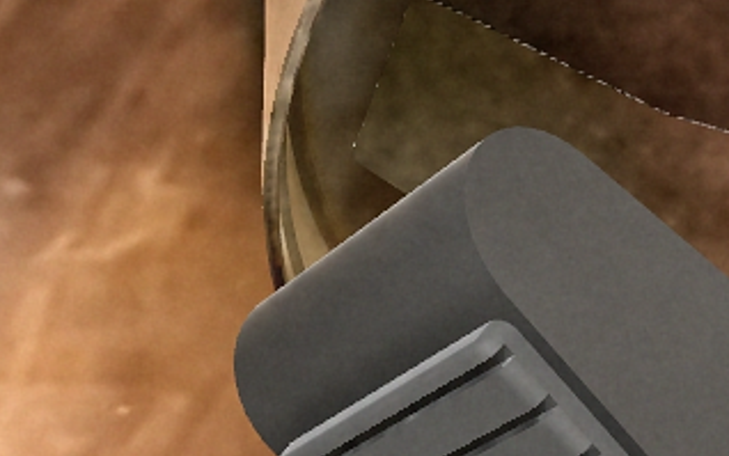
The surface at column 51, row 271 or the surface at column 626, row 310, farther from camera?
the surface at column 51, row 271

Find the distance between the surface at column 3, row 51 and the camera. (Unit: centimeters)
17.5 cm

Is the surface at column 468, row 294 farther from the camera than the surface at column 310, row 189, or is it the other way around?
the surface at column 310, row 189

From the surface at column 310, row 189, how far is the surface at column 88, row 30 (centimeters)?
2.9 cm

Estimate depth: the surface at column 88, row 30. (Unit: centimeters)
17.5 cm

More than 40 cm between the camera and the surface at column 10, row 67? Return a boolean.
false

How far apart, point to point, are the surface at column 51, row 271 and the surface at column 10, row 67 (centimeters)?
2.8 cm

